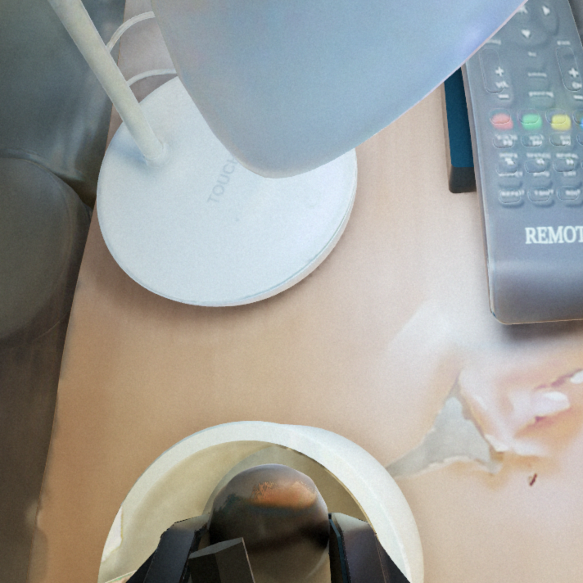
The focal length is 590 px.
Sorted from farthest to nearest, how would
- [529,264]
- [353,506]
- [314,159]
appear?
[353,506] → [529,264] → [314,159]

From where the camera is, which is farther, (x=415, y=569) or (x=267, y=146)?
(x=415, y=569)

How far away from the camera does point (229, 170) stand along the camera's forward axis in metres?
0.26

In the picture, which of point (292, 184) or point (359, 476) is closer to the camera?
point (359, 476)

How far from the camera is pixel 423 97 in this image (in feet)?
0.17

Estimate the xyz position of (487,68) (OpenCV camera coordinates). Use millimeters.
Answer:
(75, -85, 221)

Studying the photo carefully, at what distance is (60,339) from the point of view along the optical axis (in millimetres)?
751

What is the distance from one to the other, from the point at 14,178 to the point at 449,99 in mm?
604

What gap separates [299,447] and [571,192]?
133mm

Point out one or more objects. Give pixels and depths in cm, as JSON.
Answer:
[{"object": "dark grey remote", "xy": [562, 195], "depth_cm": 21.3}]

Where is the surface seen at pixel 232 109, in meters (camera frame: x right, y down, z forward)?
(-0.007, -0.021, 0.066)

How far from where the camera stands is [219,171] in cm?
26.0

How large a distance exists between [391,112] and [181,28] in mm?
28

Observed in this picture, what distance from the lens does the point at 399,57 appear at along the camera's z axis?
50mm

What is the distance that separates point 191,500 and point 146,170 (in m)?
0.14

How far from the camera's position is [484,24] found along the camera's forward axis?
46 mm

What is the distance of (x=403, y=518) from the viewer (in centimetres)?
20.2

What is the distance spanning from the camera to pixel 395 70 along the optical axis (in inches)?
1.99
